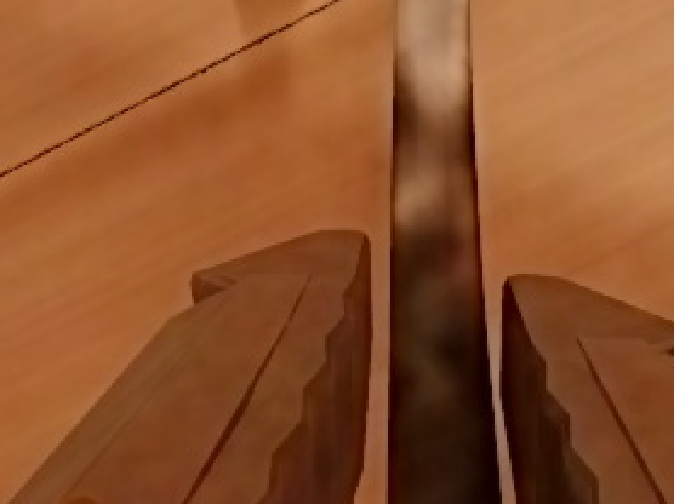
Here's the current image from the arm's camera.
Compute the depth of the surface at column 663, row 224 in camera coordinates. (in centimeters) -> The scene depth at the surface at column 663, row 224 is 15.7cm.
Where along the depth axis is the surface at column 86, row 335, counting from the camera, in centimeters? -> The photo places the surface at column 86, row 335 at a depth of 17.2cm.
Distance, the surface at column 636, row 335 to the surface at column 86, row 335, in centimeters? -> Between the surface at column 636, row 335 and the surface at column 86, row 335, the distance is 12.1cm.
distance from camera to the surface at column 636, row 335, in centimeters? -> From where the picture was taken, the surface at column 636, row 335 is about 7.0cm away.
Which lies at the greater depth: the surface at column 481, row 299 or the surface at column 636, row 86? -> Comparing the surface at column 481, row 299 with the surface at column 636, row 86, the object at greater depth is the surface at column 636, row 86.
